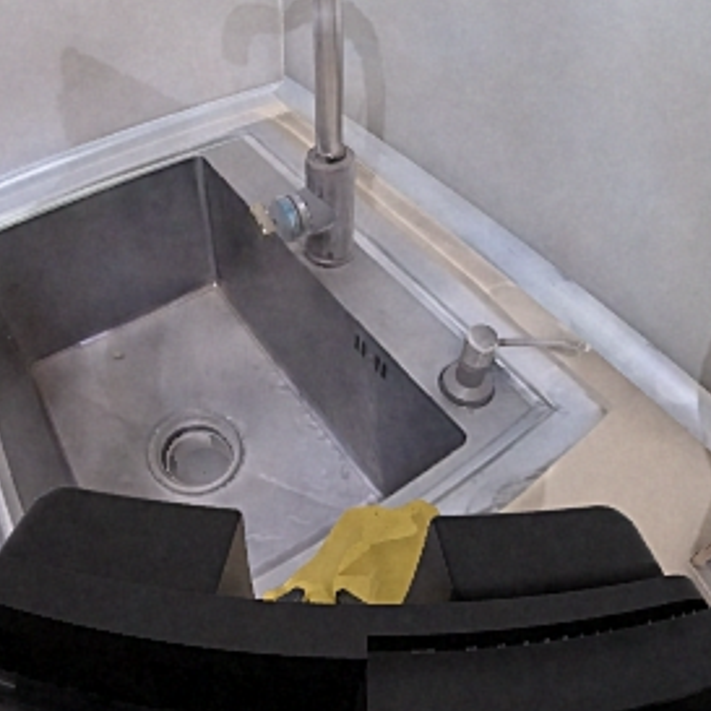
### how much behind the point at (84, 501) is the point at (298, 535)
54.0cm farther.

### How far does the point at (113, 438) lie from the point of view of this shot?
It's 64.1cm away.

### Report the point-to-point distance between the point at (298, 535) and the point at (470, 378).
Estimated: 27.5cm.

### How much depth separates the point at (381, 449) from the point at (157, 410)?
Just about 10.1cm.

### I'd like to know which is nearer the camera: the point at (384, 527) or the point at (470, 378).
The point at (384, 527) is closer to the camera.

### What is the true 3D distance from the point at (381, 449) to the point at (157, 410)?
Close to 28.2cm.

